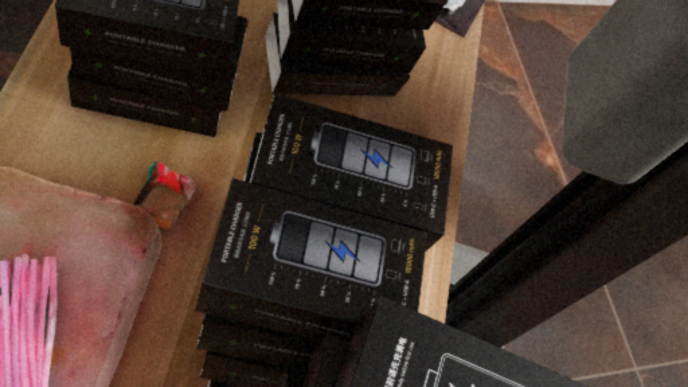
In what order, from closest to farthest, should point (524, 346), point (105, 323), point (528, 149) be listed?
1. point (105, 323)
2. point (524, 346)
3. point (528, 149)

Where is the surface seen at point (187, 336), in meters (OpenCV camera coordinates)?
(-0.174, 0.159, 0.770)

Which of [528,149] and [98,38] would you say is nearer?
[98,38]

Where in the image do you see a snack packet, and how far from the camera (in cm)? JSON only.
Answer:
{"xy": [161, 206], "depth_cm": 80.7}

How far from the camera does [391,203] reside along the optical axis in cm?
62.8

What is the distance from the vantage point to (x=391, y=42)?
888 millimetres

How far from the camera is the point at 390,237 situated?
0.611m

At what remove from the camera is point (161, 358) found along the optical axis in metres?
0.753

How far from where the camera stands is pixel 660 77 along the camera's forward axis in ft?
2.015

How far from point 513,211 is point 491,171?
0.129 m

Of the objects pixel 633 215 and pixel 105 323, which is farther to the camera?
pixel 633 215

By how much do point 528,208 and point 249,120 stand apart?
1162 millimetres

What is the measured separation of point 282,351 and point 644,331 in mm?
1458

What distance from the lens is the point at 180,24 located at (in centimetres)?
73.2

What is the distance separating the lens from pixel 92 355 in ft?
2.235

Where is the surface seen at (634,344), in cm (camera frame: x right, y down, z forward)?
(74.5, 38.7, 177.9)

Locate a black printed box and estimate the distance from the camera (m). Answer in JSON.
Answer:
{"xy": [339, 269], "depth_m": 0.584}

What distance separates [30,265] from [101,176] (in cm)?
17.1

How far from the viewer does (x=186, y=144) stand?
88.1 cm
